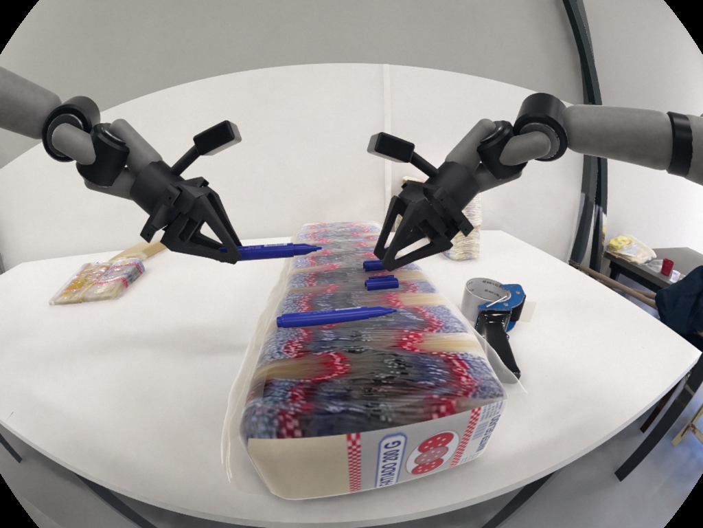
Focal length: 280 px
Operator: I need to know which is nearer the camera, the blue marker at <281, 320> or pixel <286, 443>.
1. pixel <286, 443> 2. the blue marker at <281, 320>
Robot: 1. pixel <286, 443>
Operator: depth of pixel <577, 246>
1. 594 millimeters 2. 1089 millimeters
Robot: 2. 1089 millimeters
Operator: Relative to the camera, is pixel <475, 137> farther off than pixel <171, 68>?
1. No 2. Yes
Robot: 1. No
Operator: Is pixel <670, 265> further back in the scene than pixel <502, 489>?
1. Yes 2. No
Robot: 1. Yes
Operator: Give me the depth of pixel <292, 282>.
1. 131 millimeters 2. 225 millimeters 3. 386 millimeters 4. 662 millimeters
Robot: 3. 386 millimeters
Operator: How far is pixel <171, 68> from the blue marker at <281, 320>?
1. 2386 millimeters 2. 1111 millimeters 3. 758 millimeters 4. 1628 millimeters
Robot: 2. 1111 millimeters
